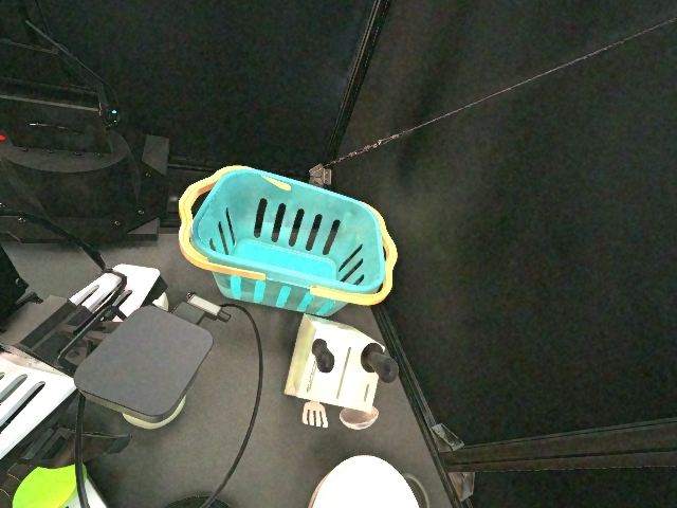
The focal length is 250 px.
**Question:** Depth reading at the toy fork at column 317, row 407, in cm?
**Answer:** About 26.0 cm from the camera.

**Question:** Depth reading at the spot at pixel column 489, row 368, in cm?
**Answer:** About 28.7 cm from the camera.

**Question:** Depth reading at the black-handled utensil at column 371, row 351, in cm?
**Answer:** About 25.3 cm from the camera.

